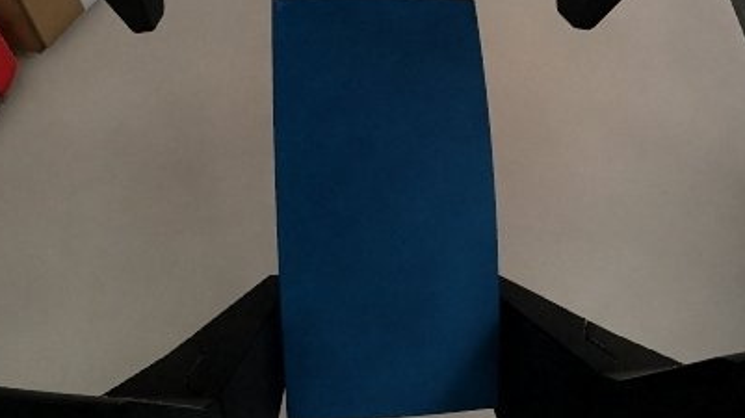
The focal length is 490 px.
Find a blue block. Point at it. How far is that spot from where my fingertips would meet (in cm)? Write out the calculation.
Where the fingertips would meet: at (377, 299), depth ≈ 11.0 cm
Blue block: at (396, 342), depth ≈ 8.5 cm
Forward = object depth - fingertip depth = 8.5 - 11.0 = -2.5 cm
Right of the fingertips ≈ 0.1 cm
Down from the fingertips ≈ 0.6 cm
Straight-line distance = √(forward² + right² + down²) = √((-2.5)² + 0.1² + 0.6²) = 2.6 cm
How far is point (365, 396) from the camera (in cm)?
8.5
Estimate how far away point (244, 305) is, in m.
0.09
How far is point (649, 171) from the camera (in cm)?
26.1
